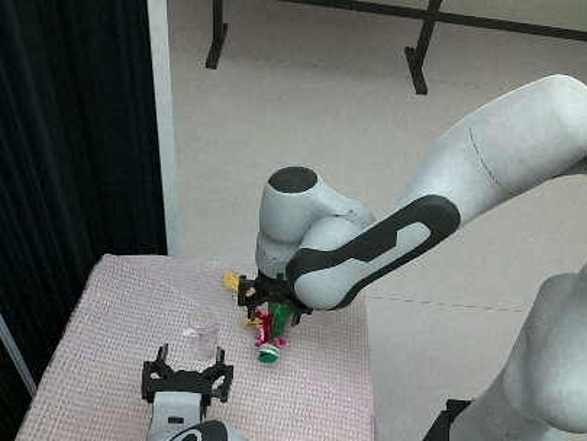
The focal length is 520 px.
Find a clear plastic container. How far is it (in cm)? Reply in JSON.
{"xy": [202, 351], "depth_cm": 101.6}
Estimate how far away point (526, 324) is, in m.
0.814
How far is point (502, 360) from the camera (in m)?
2.018
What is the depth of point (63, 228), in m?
1.162
